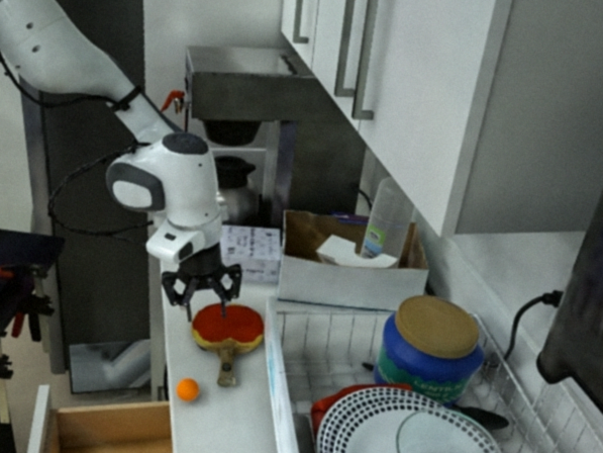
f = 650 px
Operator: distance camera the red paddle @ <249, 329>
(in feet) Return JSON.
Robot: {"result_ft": 4.4}
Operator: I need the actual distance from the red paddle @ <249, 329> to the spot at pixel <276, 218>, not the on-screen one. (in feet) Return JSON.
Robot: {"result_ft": 1.3}
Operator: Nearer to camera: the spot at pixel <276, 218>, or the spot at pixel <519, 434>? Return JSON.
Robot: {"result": "spot at pixel <519, 434>"}
